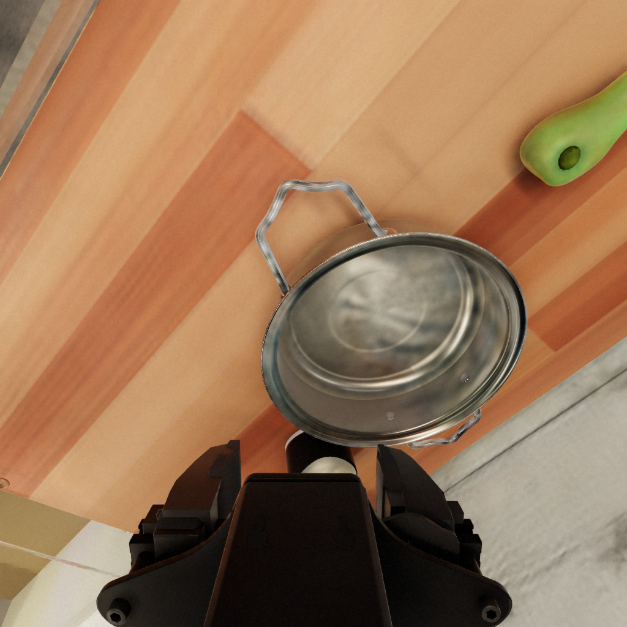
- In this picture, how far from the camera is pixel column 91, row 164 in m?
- 0.149 m.
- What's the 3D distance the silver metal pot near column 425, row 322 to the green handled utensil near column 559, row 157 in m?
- 0.082 m.
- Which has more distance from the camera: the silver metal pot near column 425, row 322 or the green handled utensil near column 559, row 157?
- The silver metal pot.
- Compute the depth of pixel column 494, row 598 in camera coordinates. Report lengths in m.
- 0.112 m.
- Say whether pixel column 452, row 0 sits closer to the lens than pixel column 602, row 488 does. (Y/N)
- Y.
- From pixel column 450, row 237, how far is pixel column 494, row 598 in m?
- 0.098 m.
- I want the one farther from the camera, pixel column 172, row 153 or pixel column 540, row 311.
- Pixel column 540, row 311.
